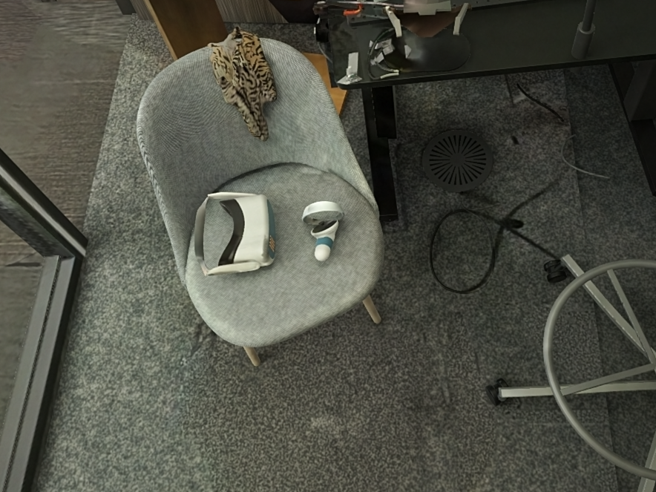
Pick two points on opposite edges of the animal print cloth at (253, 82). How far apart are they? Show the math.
Real size ≈ 12.2 cm
Endpoints: (222, 94), (273, 75)
Size in pixels = √((273 − 222)² + (94 − 75)²) = 54 px
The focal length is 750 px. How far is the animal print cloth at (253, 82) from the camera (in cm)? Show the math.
Depth = focal length × real size ÷ size in pixels = 750 × 12.2 ÷ 54 = 169.4 cm
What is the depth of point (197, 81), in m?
1.639
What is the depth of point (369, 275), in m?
1.686
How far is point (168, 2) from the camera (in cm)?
214.0
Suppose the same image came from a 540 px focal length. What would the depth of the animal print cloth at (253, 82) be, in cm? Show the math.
Depth = focal length × real size ÷ size in pixels = 540 × 12.2 ÷ 54 = 122.0 cm
